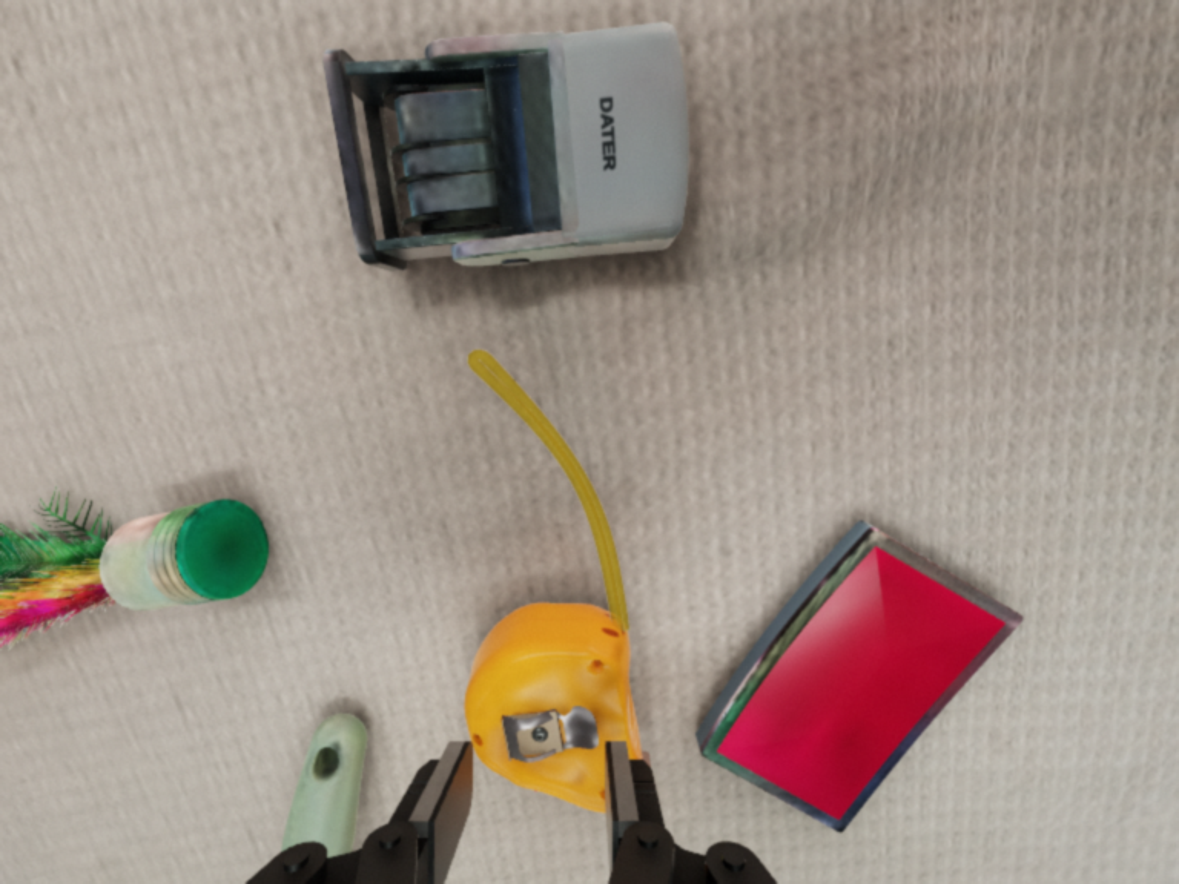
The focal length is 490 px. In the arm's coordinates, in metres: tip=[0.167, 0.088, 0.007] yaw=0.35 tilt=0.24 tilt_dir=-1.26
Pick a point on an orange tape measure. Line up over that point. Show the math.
Orange tape measure: at (535, 689)
Where the gripper would land: (544, 721)
Offset right in the image ≈ -0.003 m
Offset up in the image ≈ 0.012 m
Image right, in the arm's axes = (cos(yaw), sin(yaw)) = (cos(0.35), sin(0.35)) = (0.939, 0.343)
Image up, in the arm's axes = (-sin(yaw), cos(yaw)) = (-0.343, 0.939)
Move = offset right × image right + offset up × image up = -0.003 × (0.939, 0.343) + 0.012 × (-0.343, 0.939) = (-0.007, 0.010) m
New position = tip + move = (0.167, 0.088) + (-0.007, 0.010) = (0.160, 0.098) m
Length of the move = √((-0.007)² + 0.010²) = 0.012 m
Lined up before the move (within 0.02 m)? 0.012 < 0.02, so yes
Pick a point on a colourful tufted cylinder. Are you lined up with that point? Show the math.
Colourful tufted cylinder: at (186, 570)
Where the gripper would land: (544, 721)
Offset right in the image ≈ -0.121 m
Offset up in the image ≈ 0.057 m
Image right, in the arm's axes = (cos(yaw), sin(yaw)) = (cos(0.35), sin(0.35)) = (0.939, 0.343)
Image up, in the arm's axes = (-sin(yaw), cos(yaw)) = (-0.343, 0.939)
Move = offset right × image right + offset up × image up = -0.121 × (0.939, 0.343) + 0.057 × (-0.343, 0.939) = (-0.133, 0.012) m
New position = tip + move = (0.167, 0.088) + (-0.133, 0.012) = (0.034, 0.100) m
Length of the move = √((-0.133)² + 0.012²) = 0.134 m
Lined up (within 0.02 m)? 0.134 ≥ 0.02, so no
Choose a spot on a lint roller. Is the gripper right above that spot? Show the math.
Lint roller: at (340, 774)
Where the gripper would land: (544, 721)
Offset right in the image ≈ -0.089 m
Offset up in the image ≈ -0.045 m
Image right, in the arm's axes = (cos(yaw), sin(yaw)) = (cos(0.35), sin(0.35)) = (0.939, 0.343)
Image up, in the arm's axes = (-sin(yaw), cos(yaw)) = (-0.343, 0.939)
Move = offset right × image right + offset up × image up = -0.089 × (0.939, 0.343) + (-0.045) × (-0.343, 0.939) = (-0.068, -0.073) m
New position = tip + move = (0.167, 0.088) + (-0.068, -0.073) = (0.099, 0.015) m
Length of the move = √((-0.068)² + (-0.073)²) = 0.100 m
Lined up (within 0.02 m)? 0.100 ≥ 0.02, so no
